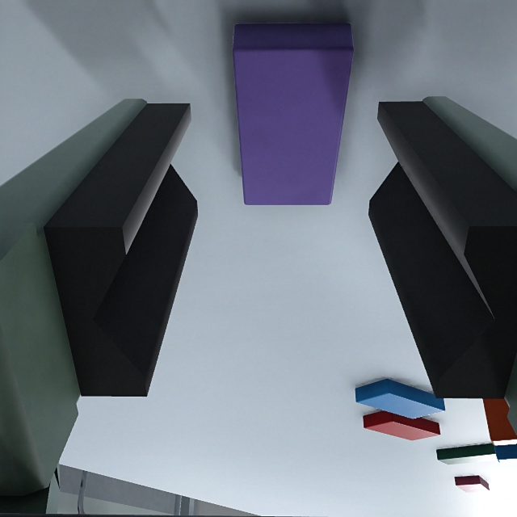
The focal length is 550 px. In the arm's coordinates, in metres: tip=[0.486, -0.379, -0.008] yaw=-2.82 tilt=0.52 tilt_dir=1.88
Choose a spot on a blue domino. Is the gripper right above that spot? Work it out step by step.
Blue domino: pixel (381, 395)
Going straight down, the gripper lands at: (283, 117)
Offset right in the image ~ 0.048 m
Offset up in the image ~ -0.175 m
Image right, in the arm's axes = (cos(yaw), sin(yaw)) = (cos(-2.82), sin(-2.82)) = (-0.949, -0.316)
Image up, in the arm's axes = (-sin(yaw), cos(yaw)) = (0.316, -0.949)
Move = offset right * image right + offset up * image up = 0.048 * (-0.949, -0.316) + (-0.175) * (0.316, -0.949) = (-0.101, 0.151) m
New position = tip + move = (0.486, -0.379) + (-0.101, 0.151) = (0.385, -0.228) m
Distance to move = sqrt((-0.101)**2 + 0.151**2) = 0.182 m
Lined up (within 0.02 m)? 0.182 >= 0.02, so no
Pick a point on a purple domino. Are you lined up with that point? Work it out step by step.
Purple domino: pixel (287, 149)
Going straight down, the gripper lands at: (283, 117)
Offset right in the image ~ 0.001 m
Offset up in the image ~ -0.009 m
Image right, in the arm's axes = (cos(yaw), sin(yaw)) = (cos(-2.82), sin(-2.82)) = (-0.949, -0.316)
Image up, in the arm's axes = (-sin(yaw), cos(yaw)) = (0.316, -0.949)
Move = offset right * image right + offset up * image up = 0.001 * (-0.949, -0.316) + (-0.009) * (0.316, -0.949) = (-0.004, 0.008) m
New position = tip + move = (0.486, -0.379) + (-0.004, 0.008) = (0.482, -0.371) m
Distance to move = sqrt((-0.004)**2 + 0.008**2) = 0.009 m
Lined up (within 0.02 m)? 0.009 < 0.02, so yes
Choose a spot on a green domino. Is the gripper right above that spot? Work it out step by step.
Green domino: pixel (451, 458)
Going straight down, the gripper lands at: (283, 117)
Offset right in the image ~ 0.119 m
Offset up in the image ~ -0.315 m
Image right, in the arm's axes = (cos(yaw), sin(yaw)) = (cos(-2.82), sin(-2.82)) = (-0.949, -0.316)
Image up, in the arm's axes = (-sin(yaw), cos(yaw)) = (0.316, -0.949)
Move = offset right * image right + offset up * image up = 0.119 * (-0.949, -0.316) + (-0.315) * (0.316, -0.949) = (-0.212, 0.261) m
New position = tip + move = (0.486, -0.379) + (-0.212, 0.261) = (0.274, -0.118) m
Distance to move = sqrt((-0.212)**2 + 0.261**2) = 0.336 m
Lined up (within 0.02 m)? 0.336 >= 0.02, so no
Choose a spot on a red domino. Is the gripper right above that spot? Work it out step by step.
Red domino: pixel (412, 425)
Going straight down, the gripper lands at: (283, 117)
Offset right in the image ~ 0.075 m
Offset up in the image ~ -0.231 m
Image right, in the arm's axes = (cos(yaw), sin(yaw)) = (cos(-2.82), sin(-2.82)) = (-0.949, -0.316)
Image up, in the arm's axes = (-sin(yaw), cos(yaw)) = (0.316, -0.949)
Move = offset right * image right + offset up * image up = 0.075 * (-0.949, -0.316) + (-0.231) * (0.316, -0.949) = (-0.144, 0.196) m
New position = tip + move = (0.486, -0.379) + (-0.144, 0.196) = (0.342, -0.183) m
Distance to move = sqrt((-0.144)**2 + 0.196**2) = 0.243 m
Lined up (within 0.02 m)? 0.243 >= 0.02, so no
